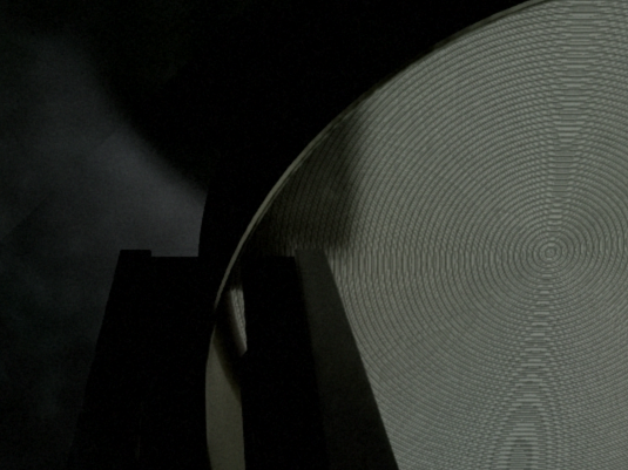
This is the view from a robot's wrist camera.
Operator: From the camera, how far is the spot at pixel (329, 40)? In inches, please.
Robot: approx. 7.2 in
Operator: Give an estimate of the distance between the spot at pixel (329, 40) and the spot at pixel (569, 175). In inches, please.
Robot: approx. 2.1 in
Operator: which one closer to camera, the spot at pixel (569, 175) or the spot at pixel (176, 368)?
Robot: the spot at pixel (176, 368)
Operator: So how far away from us is the spot at pixel (210, 238) in this picture? In inches, please.
Robot: approx. 7.4 in
Operator: Depth reading at the spot at pixel (515, 253)? In inches, please.
Robot: approx. 8.6 in
Operator: How much distance separates the camera from the spot at pixel (564, 299)? In inches, please.
Robot: approx. 8.8 in
Operator: Can you measure the spot at pixel (486, 147) to the spot at pixel (210, 238)? In inches, please.
Robot: approx. 1.9 in
Operator: Depth to the spot at pixel (486, 147), please. In inches, please.
Robot: approx. 8.3 in
